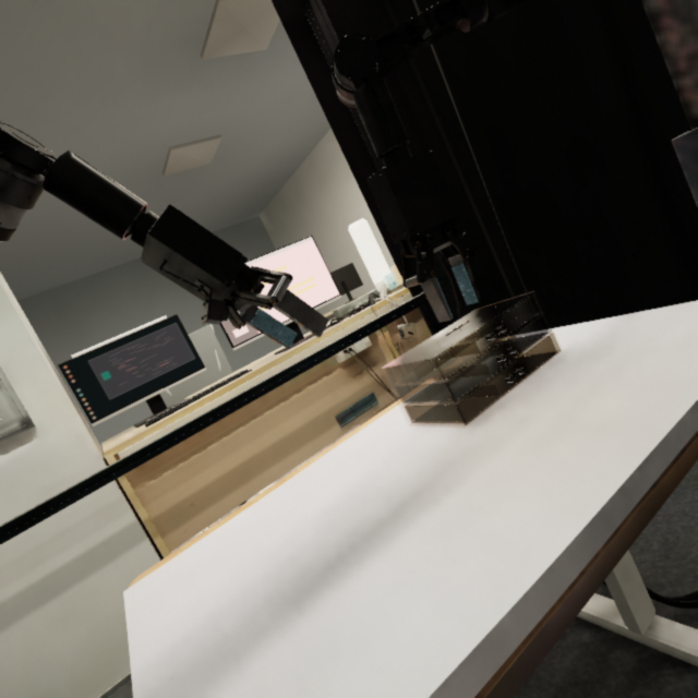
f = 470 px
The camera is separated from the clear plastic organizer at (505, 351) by 0.66 m.
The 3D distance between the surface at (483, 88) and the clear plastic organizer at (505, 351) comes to 1.39 m.
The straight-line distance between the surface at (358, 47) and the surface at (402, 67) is 1.60 m.
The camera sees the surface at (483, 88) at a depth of 1.66 m.
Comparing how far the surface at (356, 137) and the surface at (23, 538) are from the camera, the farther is the surface at (356, 137).
